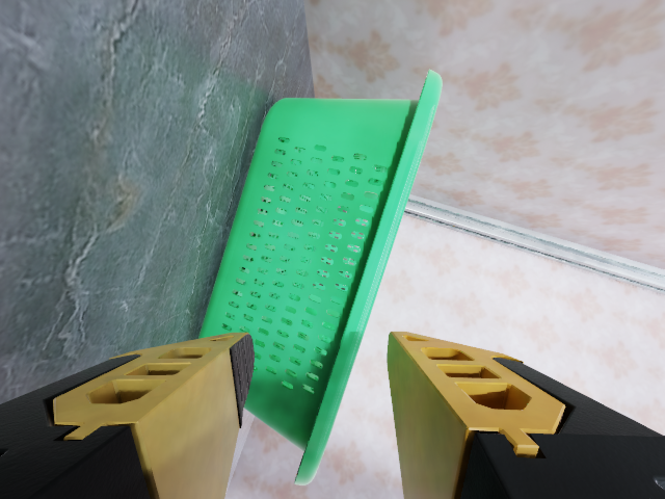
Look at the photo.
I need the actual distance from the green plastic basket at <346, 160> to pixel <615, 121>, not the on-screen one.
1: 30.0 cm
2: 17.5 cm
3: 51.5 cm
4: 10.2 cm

1

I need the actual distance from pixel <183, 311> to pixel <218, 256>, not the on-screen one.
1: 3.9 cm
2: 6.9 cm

1

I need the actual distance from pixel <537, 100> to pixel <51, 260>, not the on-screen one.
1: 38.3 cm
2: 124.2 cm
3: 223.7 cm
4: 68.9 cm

1

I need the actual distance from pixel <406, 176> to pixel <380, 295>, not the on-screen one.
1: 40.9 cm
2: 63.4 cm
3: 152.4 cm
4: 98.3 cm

1

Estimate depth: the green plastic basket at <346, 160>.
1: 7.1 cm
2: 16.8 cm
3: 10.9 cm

2

